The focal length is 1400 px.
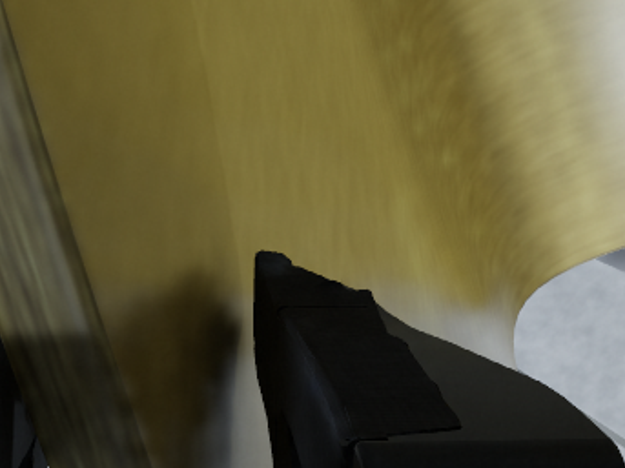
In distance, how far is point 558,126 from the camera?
583 millimetres

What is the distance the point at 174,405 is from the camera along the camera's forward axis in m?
0.136

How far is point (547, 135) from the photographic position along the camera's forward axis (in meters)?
0.584

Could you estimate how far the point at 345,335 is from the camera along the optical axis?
0.132 metres

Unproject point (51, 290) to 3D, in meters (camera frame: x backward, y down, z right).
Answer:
(-0.115, 0.005, -0.022)

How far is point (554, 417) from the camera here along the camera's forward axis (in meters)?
0.104

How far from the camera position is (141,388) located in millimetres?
126

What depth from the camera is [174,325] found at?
14.2cm

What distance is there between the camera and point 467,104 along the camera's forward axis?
0.558 metres

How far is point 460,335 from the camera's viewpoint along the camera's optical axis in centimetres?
39.1

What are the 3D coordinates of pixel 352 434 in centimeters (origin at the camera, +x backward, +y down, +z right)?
(-9.8, 1.4, 0.3)
